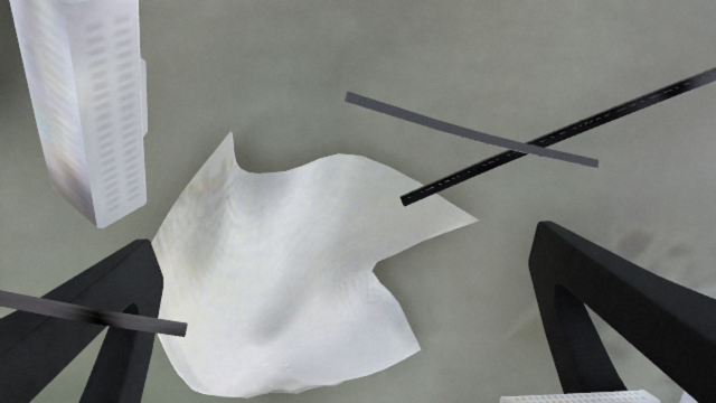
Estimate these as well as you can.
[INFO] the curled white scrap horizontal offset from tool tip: left by 0.4 in
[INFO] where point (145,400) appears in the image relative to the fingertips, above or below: below
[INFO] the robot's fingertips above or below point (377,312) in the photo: above
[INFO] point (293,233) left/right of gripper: left
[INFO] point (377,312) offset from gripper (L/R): right by 0.3 in
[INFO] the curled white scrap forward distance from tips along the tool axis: 0.2 in
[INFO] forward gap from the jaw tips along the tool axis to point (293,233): 0.4 in
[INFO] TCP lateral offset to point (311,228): left by 0.3 in
